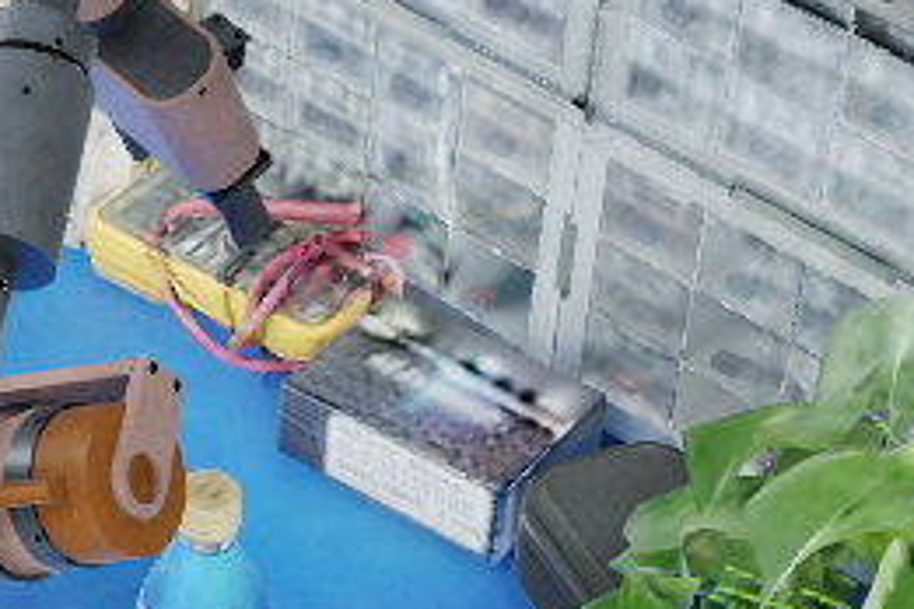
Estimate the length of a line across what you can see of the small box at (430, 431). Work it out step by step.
Real span ≈ 11.1 cm
Opposite edges: (390, 510), (481, 336)
Apparent span = √((481 - 390)² + (510 - 336)²) = 196 px
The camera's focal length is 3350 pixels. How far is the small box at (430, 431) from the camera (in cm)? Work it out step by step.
Distance = focal length · real span / apparent span = 3350 · 11.1 / 196 = 189.7 cm
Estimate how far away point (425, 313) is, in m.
1.829
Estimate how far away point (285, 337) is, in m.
1.844
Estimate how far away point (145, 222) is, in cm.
190.7
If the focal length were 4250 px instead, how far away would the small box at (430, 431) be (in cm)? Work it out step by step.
Distance = focal length · real span / apparent span = 4250 · 11.1 / 196 = 240.7 cm
